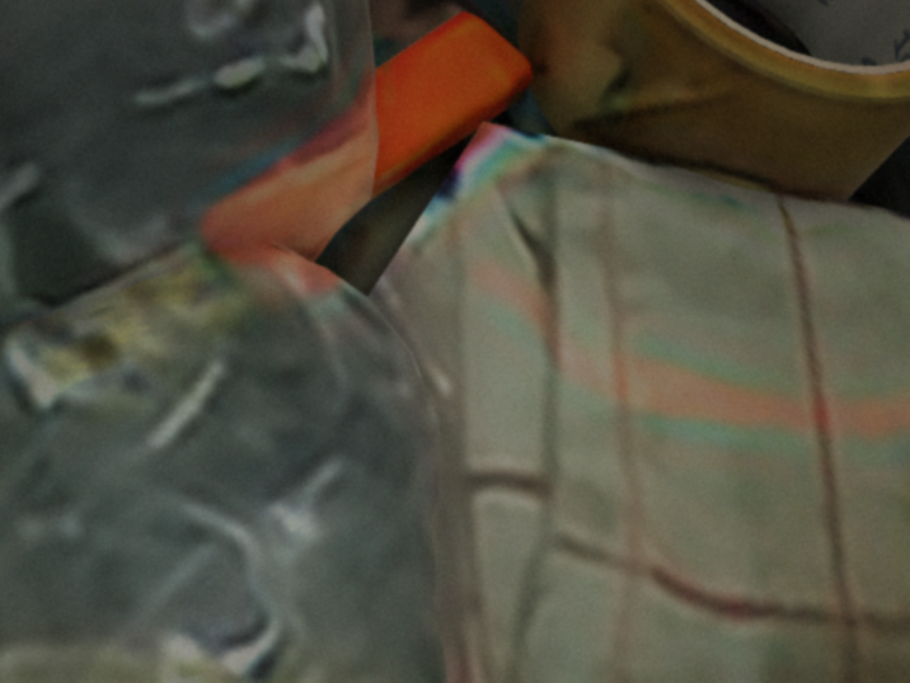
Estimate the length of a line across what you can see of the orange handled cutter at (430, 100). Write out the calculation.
Actual size ≈ 2.2 cm
Endpoints: (399, 54), (457, 141)
Size in pixels = sqrt((457 - 399)^2 + (141 - 54)^2) = 105 px
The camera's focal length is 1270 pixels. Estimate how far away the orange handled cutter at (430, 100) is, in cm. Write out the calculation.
Distance from the camera = focal length * actual size / size in pixels = 1270 * 2.2 / 105 = 26.6 cm
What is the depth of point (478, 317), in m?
0.233
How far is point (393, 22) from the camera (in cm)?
29.3
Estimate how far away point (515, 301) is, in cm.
23.8
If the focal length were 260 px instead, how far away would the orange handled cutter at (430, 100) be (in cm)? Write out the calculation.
Distance from the camera = focal length * actual size / size in pixels = 260 * 2.2 / 105 = 5.4 cm
